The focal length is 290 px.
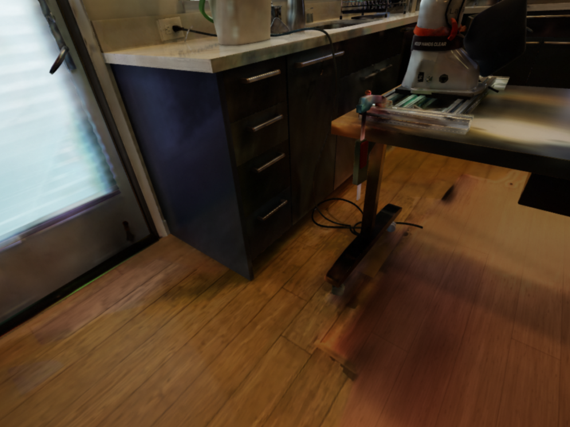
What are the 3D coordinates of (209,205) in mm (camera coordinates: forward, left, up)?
(1237, 323, 32)

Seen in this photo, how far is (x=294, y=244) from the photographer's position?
1543 mm

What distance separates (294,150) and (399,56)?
3.892ft

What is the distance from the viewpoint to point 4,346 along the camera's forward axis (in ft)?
3.68

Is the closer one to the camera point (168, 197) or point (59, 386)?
point (59, 386)

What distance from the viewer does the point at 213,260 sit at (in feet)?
4.82

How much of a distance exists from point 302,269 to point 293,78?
826mm

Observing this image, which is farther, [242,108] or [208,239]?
[208,239]

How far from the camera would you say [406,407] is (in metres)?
0.91

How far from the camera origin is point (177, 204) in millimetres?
1415

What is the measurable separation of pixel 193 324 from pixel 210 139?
727 millimetres

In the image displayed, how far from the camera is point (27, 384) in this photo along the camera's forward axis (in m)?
1.00

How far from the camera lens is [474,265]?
4.500ft

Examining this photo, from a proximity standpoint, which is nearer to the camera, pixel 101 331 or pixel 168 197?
pixel 101 331

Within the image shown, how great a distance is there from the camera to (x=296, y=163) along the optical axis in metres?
1.34

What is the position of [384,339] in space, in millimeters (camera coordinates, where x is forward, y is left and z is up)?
(1090, -361, -464)

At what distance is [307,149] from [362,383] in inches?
37.84

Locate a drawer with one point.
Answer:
(256, 185)
